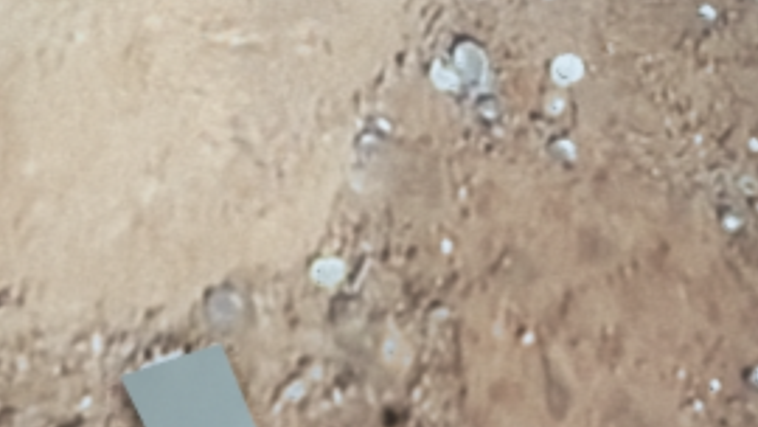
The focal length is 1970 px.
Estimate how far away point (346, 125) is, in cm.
65.6
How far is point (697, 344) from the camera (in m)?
0.622
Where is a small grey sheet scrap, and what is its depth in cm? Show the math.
Pixel: (206, 394)
Edges: (140, 419), (238, 387)
Span in pixels = √((238 - 140)² + (419 - 387)²) = 103 px
Actual span ≈ 3.1 cm
Distance from the camera = focal length · actual span / span in pixels = 1970 · 3.1 / 103 = 59.3 cm
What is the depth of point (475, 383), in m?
0.612
